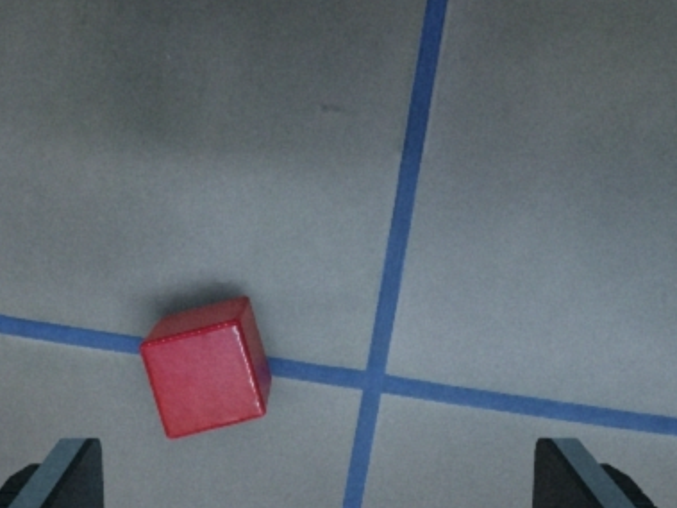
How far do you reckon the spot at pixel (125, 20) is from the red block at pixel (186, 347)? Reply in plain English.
Around 165mm.
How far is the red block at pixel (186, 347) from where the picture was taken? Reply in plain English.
Maybe 342mm.
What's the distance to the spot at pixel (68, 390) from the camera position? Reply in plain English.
I'd say 396mm.
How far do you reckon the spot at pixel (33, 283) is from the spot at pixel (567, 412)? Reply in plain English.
That's roughly 292mm.
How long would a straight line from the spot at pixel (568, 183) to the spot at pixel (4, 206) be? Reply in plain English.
roughly 291mm
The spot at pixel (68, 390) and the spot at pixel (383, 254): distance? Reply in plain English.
184mm
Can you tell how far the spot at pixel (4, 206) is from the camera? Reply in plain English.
The spot at pixel (4, 206) sits about 377mm away.
